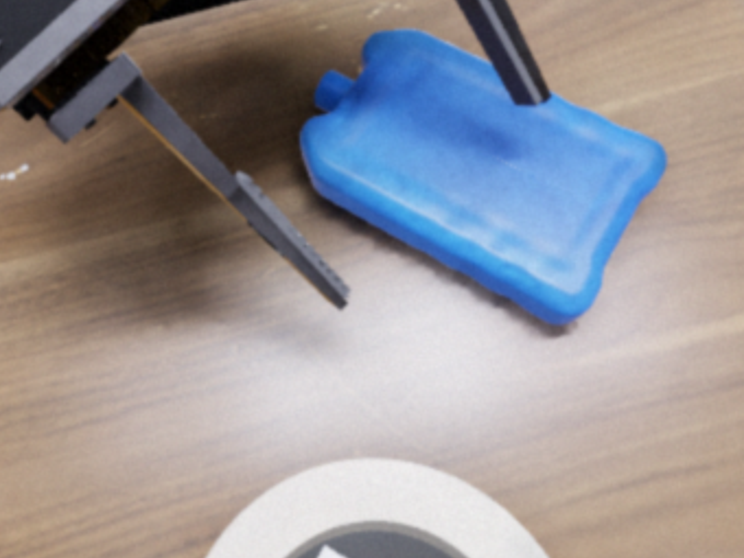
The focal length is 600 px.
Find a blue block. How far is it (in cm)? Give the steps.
Position in the image: (556, 219)
Opposite edges: (321, 80), (619, 241)
Size in pixels = √((619 − 321)² + (241 − 80)²) = 339 px
True size ≈ 13.8 cm
Depth = focal length × true size ÷ size in pixels = 600 × 13.8 ÷ 339 = 24.4 cm
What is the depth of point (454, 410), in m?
0.24
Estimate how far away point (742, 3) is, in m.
0.29
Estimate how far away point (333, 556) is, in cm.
17.8
